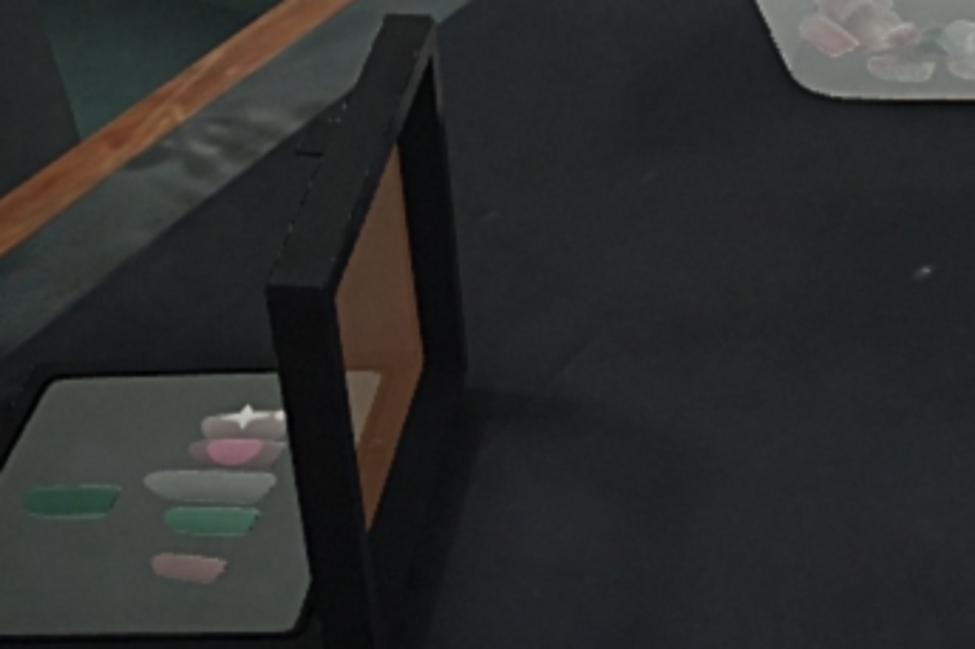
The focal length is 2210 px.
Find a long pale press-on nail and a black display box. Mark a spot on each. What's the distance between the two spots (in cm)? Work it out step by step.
Long pale press-on nail: at (160, 486), depth ≈ 45.3 cm
Black display box: at (29, 619), depth ≈ 42.6 cm
Offset across the image ≈ 2.8 cm
Depth offset = 45.3 − 42.6 = 2.7 cm
Straight-line distance = √(offset across the image² + depth offset²) = √(2.8² + 2.7²) = 3.9 cm
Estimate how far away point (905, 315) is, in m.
0.497
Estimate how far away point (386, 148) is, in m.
0.402
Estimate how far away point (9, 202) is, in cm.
57.5
